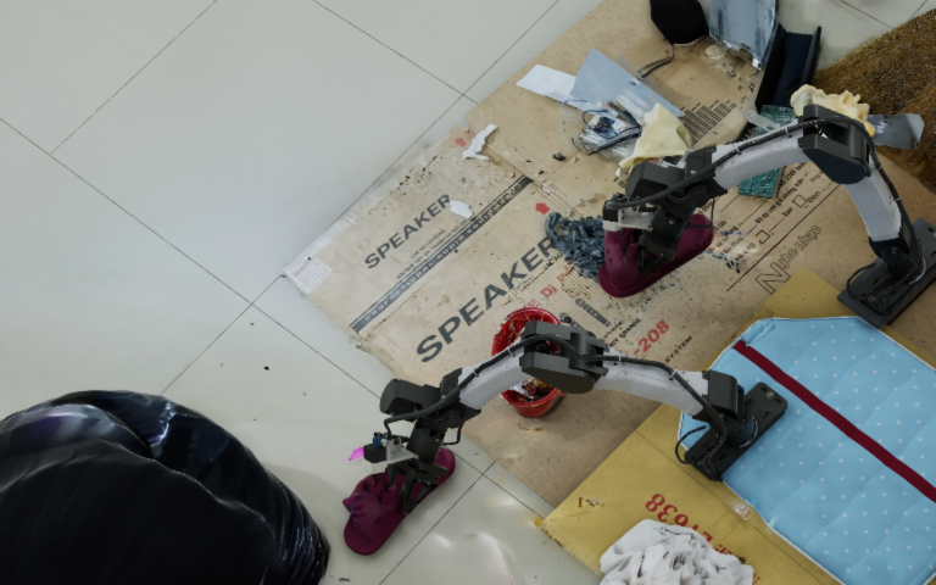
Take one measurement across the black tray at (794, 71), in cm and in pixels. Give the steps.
True size: about 9.4 cm
Opposite edges: (767, 63), (812, 77)
Apparent size = sqrt((812 - 767)^2 + (77 - 63)^2) = 47 px
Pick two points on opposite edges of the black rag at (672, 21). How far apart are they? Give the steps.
True size: about 10.2 cm
Opposite edges: (654, 24), (705, 16)
Apparent size = sqrt((705 - 654)^2 + (24 - 16)^2) = 52 px
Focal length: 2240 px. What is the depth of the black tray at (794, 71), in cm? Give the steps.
Distance = focal length * true size / apparent size = 2240 * 9.4 / 47 = 448.0 cm
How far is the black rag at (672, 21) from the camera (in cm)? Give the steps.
Distance = focal length * true size / apparent size = 2240 * 10.2 / 52 = 439.4 cm
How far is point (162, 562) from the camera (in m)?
3.67
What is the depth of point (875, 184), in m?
3.76
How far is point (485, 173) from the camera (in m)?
4.33
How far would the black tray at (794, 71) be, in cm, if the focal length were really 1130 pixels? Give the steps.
Distance = focal length * true size / apparent size = 1130 * 9.4 / 47 = 226.0 cm
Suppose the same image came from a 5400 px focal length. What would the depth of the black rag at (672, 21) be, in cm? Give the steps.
Distance = focal length * true size / apparent size = 5400 * 10.2 / 52 = 1059.2 cm
